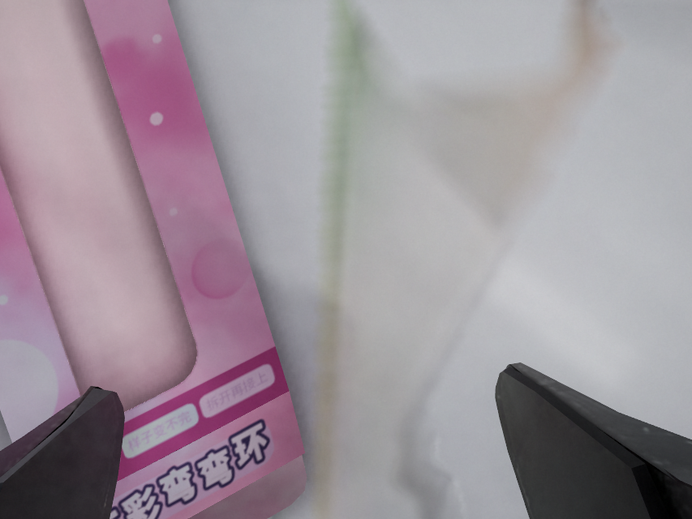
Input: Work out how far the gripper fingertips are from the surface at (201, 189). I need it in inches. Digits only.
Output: 2.6
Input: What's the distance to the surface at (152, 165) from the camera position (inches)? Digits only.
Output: 7.0
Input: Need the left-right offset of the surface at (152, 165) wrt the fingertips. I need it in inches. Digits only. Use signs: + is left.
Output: 1.5
